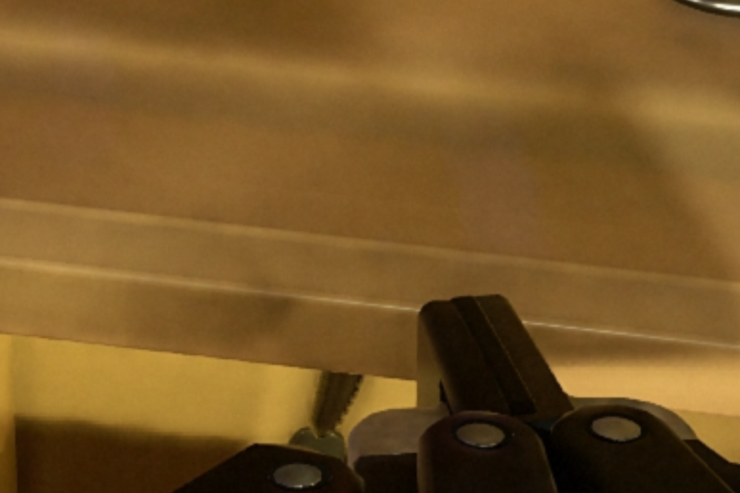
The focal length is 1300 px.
right of the claw: the spot at column 43, row 71? (Y/N) Answer: N
Tell me how far into the scene the spot at column 456, row 226 sits, measured from the camera. [metres] Number only. Answer: 0.196
For the spot at column 43, row 71, give the up-or-down offset from the gripper's boresight in the wrist image. [metres] Number only. Count up as positive. Answer: +0.025
Along the tool's pointing axis, how far past the tip is the spot at column 43, row 71 (metres)? Number only. Answer: 0.063
